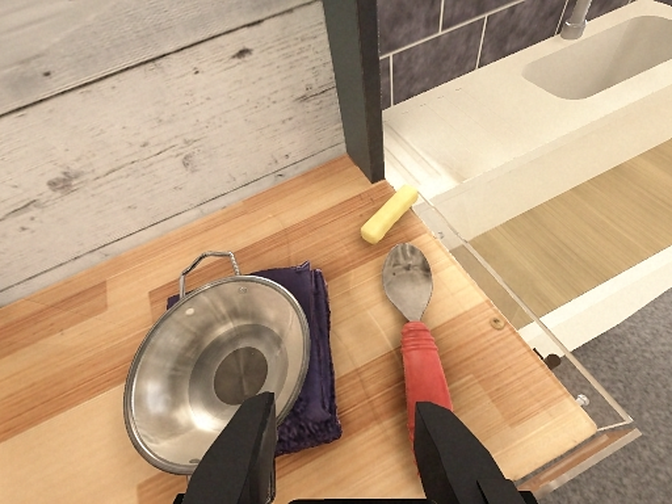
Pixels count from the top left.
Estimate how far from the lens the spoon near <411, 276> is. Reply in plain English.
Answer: The depth is 8.5 inches.
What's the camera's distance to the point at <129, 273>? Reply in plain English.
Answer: The camera is 10.2 inches from the point at <129, 273>.
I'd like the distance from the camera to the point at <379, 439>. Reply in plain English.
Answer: It's about 6.7 inches away.
